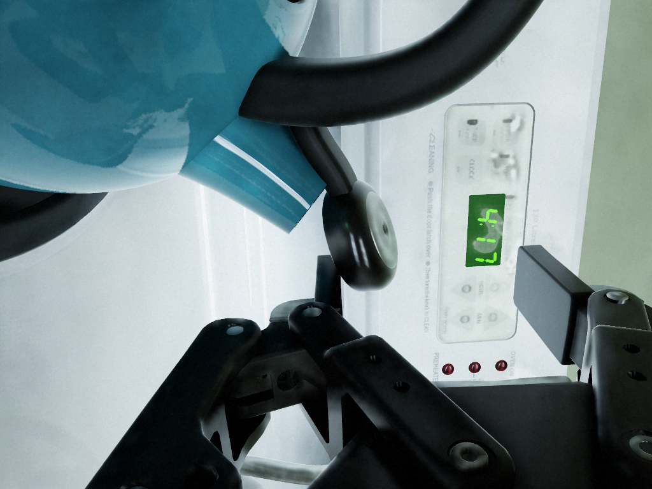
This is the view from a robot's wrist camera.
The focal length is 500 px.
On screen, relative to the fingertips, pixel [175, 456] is lower.
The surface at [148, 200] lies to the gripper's left.
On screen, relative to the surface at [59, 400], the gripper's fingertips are higher.
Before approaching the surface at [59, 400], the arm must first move 15.2 centimeters to the left and 7.4 centimeters down.
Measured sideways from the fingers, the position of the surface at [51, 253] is 15.1 centimeters to the left.
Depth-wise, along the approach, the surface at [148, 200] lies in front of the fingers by 11.4 centimeters.
